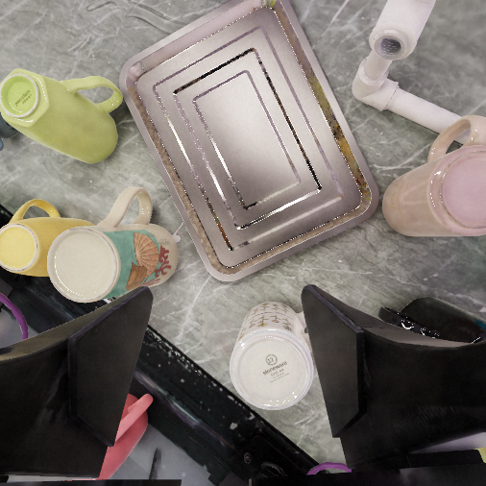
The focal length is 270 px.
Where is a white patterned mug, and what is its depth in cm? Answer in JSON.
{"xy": [277, 341], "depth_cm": 27.1}
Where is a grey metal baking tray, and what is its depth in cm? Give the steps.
Position in the image: (302, 164)
Opposite edges: (193, 21), (302, 250)
Span in pixels = √((302 − 193)² + (250 − 21)²) = 254 px
Physical span ≈ 34.7 cm
Distance = focal length × physical span ÷ span in pixels = 270 × 34.7 ÷ 254 = 36.9 cm
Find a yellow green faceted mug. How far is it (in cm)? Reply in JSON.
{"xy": [63, 120], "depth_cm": 30.6}
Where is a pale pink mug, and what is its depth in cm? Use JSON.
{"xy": [483, 202], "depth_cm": 25.2}
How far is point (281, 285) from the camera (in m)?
0.39
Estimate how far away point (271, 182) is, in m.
0.38
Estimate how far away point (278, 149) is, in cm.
37.4
